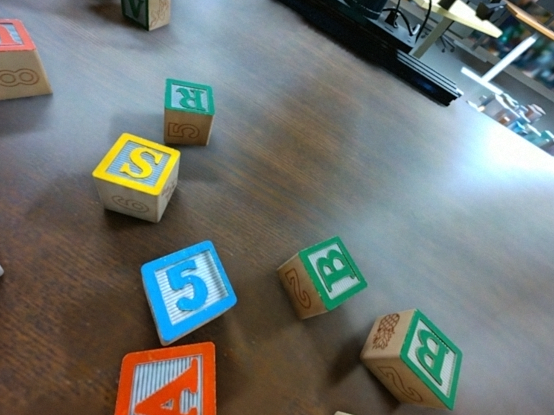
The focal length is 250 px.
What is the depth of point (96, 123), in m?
0.162
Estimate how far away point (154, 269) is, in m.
0.099
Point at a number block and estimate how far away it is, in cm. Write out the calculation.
Pixel: (175, 292)
Edge pixels: (169, 255), (201, 326)
Size in pixels = √((201 − 169)² + (326 − 255)²) = 78 px
Real size ≈ 3.0 cm
Distance from the camera = focal length × real size ÷ size in pixels = 250 × 3.0 ÷ 78 = 9.6 cm
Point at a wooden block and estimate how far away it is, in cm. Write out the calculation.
Pixel: (125, 181)
Edge pixels: (99, 164), (173, 190)
Size in pixels = √((173 − 99)² + (190 − 164)²) = 78 px
Real size ≈ 3.9 cm
Distance from the camera = focal length × real size ÷ size in pixels = 250 × 3.9 ÷ 78 = 12.5 cm
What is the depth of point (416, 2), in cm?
105.4
